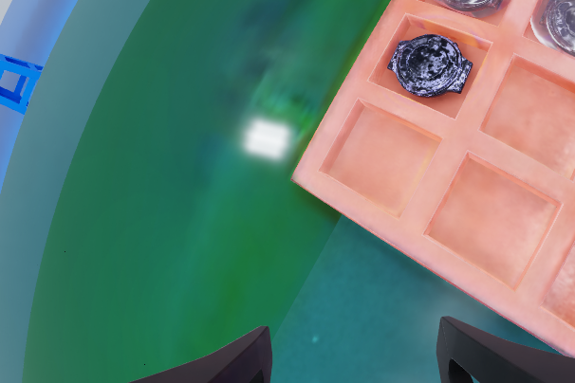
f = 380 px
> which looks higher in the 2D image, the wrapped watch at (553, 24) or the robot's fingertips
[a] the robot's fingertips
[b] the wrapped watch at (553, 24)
[b]
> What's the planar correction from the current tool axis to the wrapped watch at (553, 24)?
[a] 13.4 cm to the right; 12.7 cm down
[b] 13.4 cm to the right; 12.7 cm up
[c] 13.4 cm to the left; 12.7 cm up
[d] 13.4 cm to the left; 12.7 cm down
[b]
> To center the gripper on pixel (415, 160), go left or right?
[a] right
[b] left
[a]
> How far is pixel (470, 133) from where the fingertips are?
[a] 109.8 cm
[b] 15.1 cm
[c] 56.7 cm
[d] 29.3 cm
[b]
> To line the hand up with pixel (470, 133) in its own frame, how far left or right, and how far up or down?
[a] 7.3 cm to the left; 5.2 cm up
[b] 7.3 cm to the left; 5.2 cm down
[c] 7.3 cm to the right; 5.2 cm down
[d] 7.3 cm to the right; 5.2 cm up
[d]
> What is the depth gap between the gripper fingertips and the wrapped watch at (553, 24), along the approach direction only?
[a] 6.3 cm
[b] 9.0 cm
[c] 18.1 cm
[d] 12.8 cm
[d]
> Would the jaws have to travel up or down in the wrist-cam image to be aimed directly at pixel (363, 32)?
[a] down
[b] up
[b]
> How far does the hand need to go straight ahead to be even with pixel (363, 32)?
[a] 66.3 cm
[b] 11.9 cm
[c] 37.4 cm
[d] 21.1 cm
[d]
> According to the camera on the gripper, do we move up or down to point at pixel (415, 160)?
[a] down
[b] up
[b]
